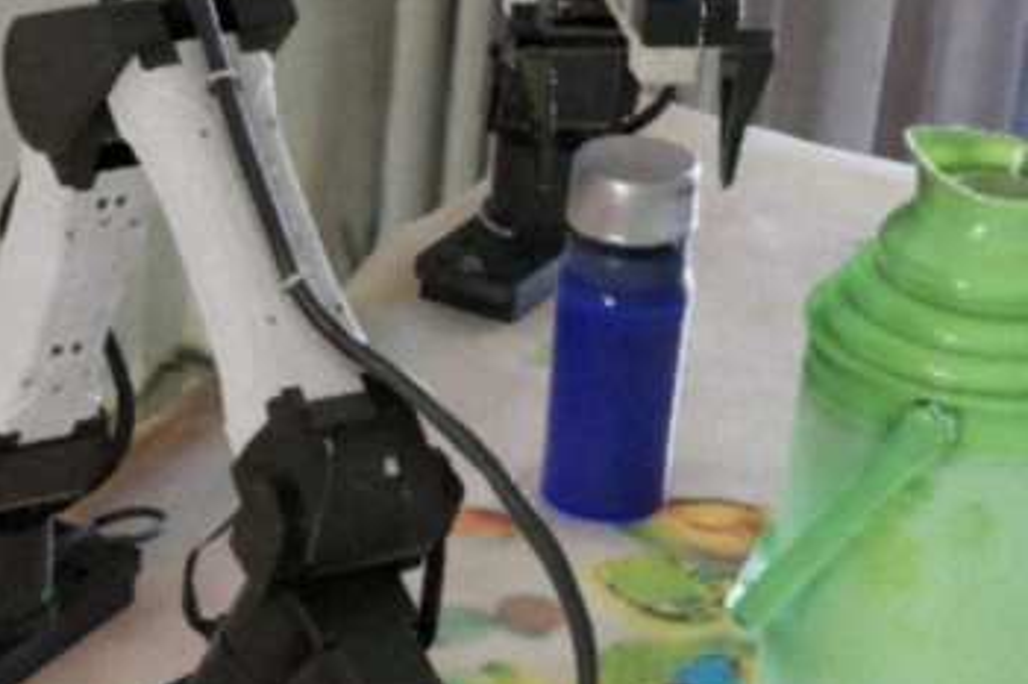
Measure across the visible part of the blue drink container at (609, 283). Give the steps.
Actual size ≈ 6.9 cm
Opposite edges: (549, 371), (677, 381)
Apparent size = √((677 - 549)² + (381 - 371)²) = 128 px
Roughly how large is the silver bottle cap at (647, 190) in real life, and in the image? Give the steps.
Actual size ≈ 6.8 cm
Opposite edges: (569, 190), (698, 190)
Apparent size = 698 - 569 = 129 px
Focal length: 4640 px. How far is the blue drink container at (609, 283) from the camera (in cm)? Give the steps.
Distance from the camera = focal length · actual size / apparent size = 4640 · 6.9 / 128 = 250.1 cm
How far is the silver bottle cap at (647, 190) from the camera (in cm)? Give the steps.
Distance from the camera = focal length · actual size / apparent size = 4640 · 6.8 / 129 = 244.6 cm
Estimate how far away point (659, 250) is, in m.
2.479
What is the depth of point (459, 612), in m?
2.458
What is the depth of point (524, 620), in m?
2.453
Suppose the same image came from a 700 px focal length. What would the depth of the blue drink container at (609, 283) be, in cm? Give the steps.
Distance from the camera = focal length · actual size / apparent size = 700 · 6.9 / 128 = 37.7 cm
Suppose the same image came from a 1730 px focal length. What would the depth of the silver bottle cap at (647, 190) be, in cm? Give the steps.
Distance from the camera = focal length · actual size / apparent size = 1730 · 6.8 / 129 = 91.2 cm
